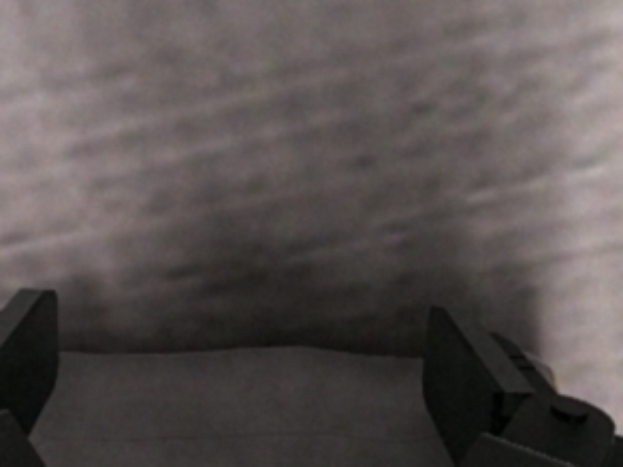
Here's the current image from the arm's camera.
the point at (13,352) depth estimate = 12 cm
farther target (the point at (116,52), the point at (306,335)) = the point at (306,335)
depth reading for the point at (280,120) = 15 cm
